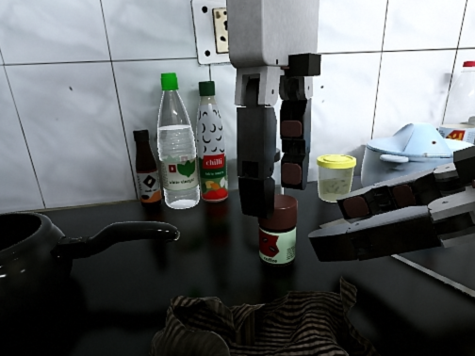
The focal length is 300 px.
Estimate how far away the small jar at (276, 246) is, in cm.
42.5
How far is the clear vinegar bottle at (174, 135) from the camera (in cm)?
60.3
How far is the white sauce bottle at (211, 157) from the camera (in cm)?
64.0
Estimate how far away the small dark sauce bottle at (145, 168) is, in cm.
64.0
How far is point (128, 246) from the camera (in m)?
0.517
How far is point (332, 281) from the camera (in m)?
0.400
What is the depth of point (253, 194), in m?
0.343
